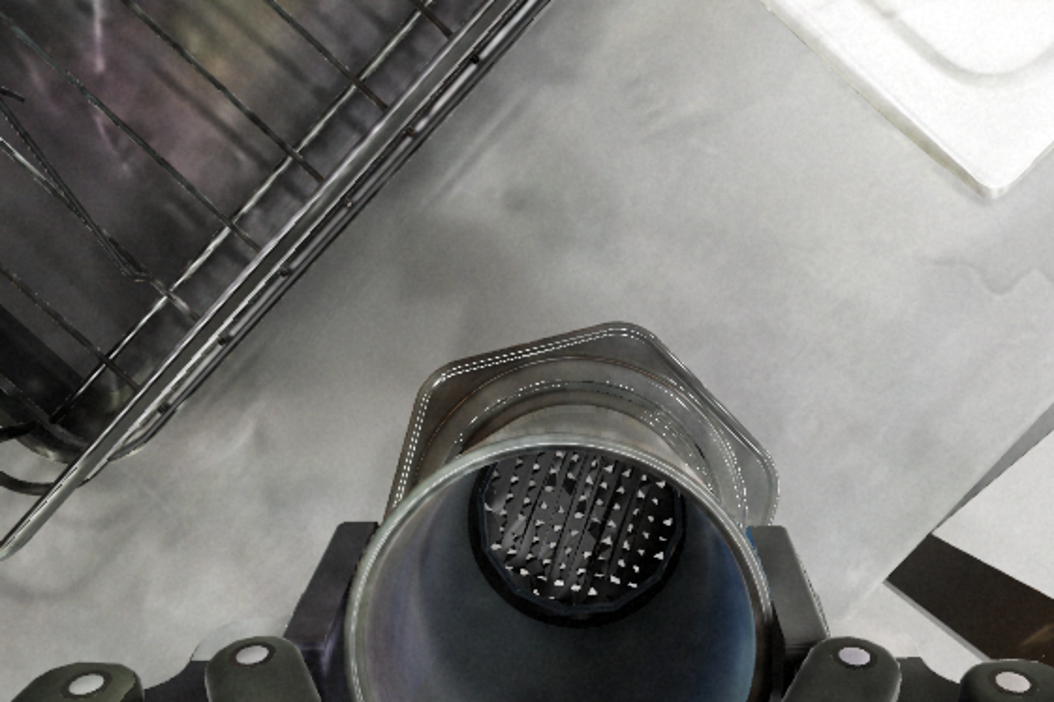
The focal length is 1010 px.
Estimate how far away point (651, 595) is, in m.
0.275
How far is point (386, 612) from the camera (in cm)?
16.4
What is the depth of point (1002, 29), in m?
0.332
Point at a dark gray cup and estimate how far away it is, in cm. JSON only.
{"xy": [540, 687], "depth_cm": 21.6}
